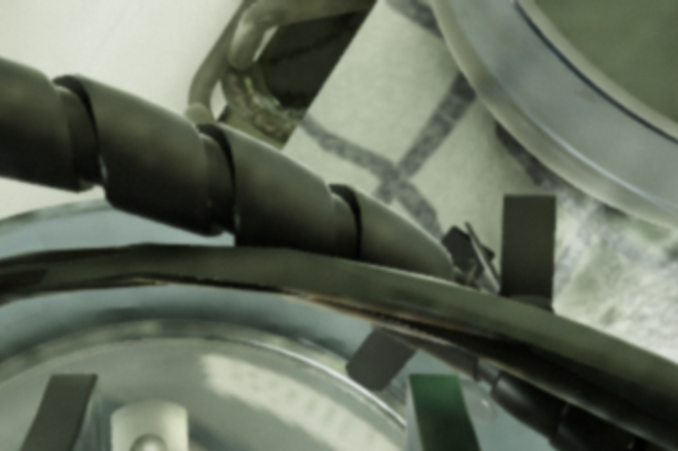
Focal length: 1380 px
(1) Where along the depth axis is the spot at pixel [665, 179], counting from the camera? Give it in m.
Solution: 0.279 m
(2) How much further along its pointing direction must the tool tip go to reach the level of the spot at pixel [301, 333]? Give it in m.
Solution: 0.124 m
(3) To get the tool pointing straight at the spot at pixel [487, 98], which way do I go and by how much? Give it in m.
Solution: right by 0.047 m, then up by 0.020 m
(4) Looking at the image, how far left or right of the fingertips is the spot at pixel [301, 333]? Give it in m.
Solution: right by 0.005 m
